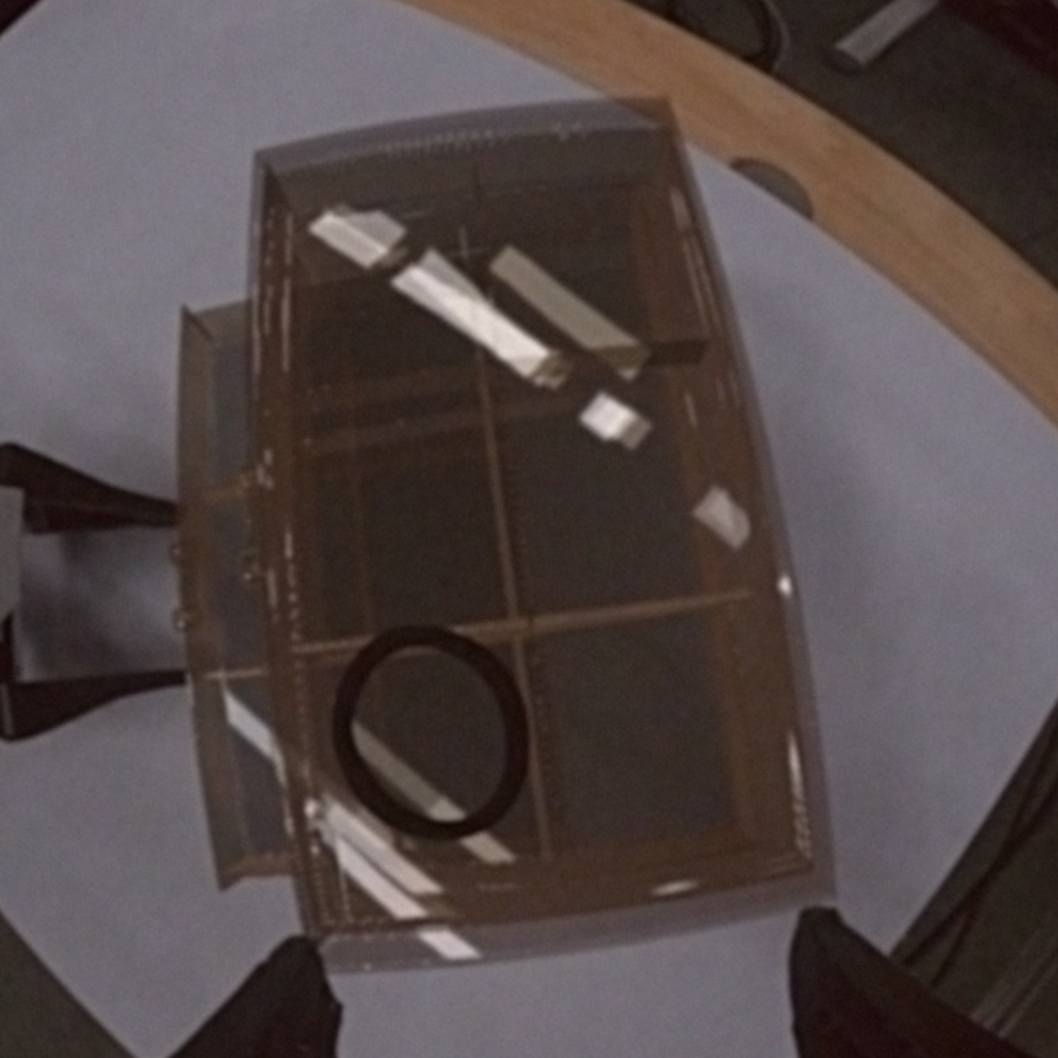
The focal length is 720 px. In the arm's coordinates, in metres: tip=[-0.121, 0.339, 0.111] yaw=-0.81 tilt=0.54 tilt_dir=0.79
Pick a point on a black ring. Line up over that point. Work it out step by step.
Black ring: pixel (518, 749)
Where the gripper would land: (555, 847)
Gap right in the image: about -0.006 m
Gap up in the image: about 0.025 m
Image right, in the arm's axes = (cos(yaw), sin(yaw)) = (cos(-0.81), sin(-0.81)) = (0.689, -0.724)
Image up, in the arm's axes = (-sin(yaw), cos(yaw)) = (0.724, 0.689)
Move = gap right * image right + gap up * image up = -0.006 * (0.689, -0.724) + 0.025 * (0.724, 0.689) = (0.014, 0.022) m
Goal = tip + move = (-0.121, 0.339) + (0.014, 0.022) = (-0.107, 0.361) m
Distance to move = sqrt(0.014^2 + 0.022^2) = 0.026 m
Lined up already (within 0.02 m)? 0.026 >= 0.02, so no
